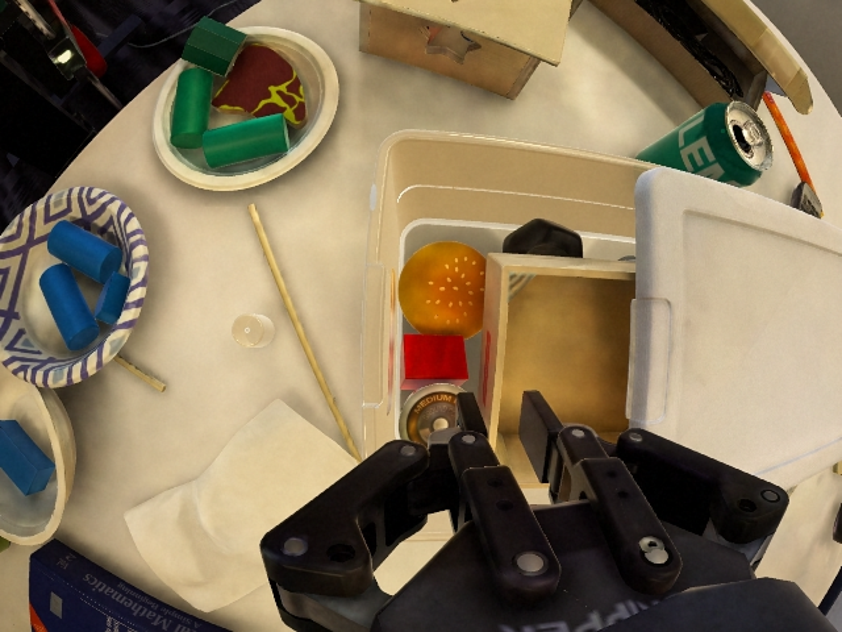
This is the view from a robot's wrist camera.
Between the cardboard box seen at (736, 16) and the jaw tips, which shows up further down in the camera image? The jaw tips.
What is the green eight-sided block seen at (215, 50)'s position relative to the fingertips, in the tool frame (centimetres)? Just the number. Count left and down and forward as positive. 18.1, -21.1, 13.7
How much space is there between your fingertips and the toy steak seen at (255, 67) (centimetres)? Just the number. 30.4
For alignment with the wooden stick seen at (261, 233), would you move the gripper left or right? left
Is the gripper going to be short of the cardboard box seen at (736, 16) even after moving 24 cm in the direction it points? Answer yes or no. No.
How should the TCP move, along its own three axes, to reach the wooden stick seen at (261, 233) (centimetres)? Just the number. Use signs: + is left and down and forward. 14.1, -6.7, 13.8
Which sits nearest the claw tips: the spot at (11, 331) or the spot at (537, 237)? spot at (537, 237)
